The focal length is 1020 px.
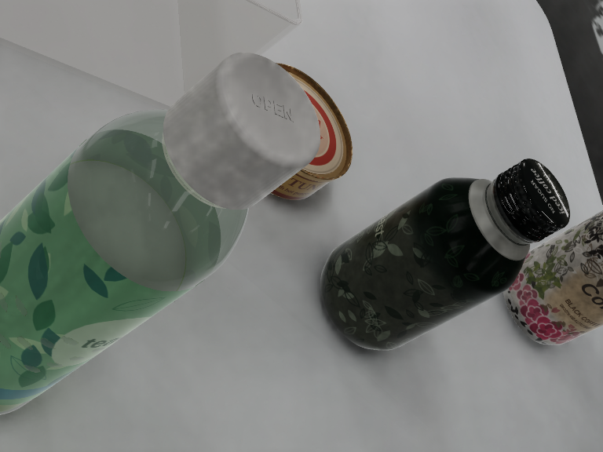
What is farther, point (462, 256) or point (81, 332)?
point (462, 256)

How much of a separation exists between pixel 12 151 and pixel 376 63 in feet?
1.068

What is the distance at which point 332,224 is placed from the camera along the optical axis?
0.594m

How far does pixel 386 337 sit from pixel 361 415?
0.043 meters

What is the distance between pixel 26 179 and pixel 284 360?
15.6 cm

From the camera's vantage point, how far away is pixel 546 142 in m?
0.844

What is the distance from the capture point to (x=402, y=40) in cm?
75.7

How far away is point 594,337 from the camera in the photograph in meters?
0.745

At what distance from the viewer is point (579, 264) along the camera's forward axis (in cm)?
64.0

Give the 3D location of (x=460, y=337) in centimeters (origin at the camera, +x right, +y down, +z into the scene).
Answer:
(9.8, 6.9, 62.9)

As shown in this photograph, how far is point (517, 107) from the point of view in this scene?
2.750 ft

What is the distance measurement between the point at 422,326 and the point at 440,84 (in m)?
0.285

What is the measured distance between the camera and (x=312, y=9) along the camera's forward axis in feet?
2.266

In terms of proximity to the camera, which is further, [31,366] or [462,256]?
[462,256]

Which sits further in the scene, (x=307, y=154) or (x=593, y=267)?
(x=593, y=267)

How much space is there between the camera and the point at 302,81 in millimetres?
595

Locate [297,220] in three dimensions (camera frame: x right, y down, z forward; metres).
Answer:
(-0.002, -0.003, 0.574)
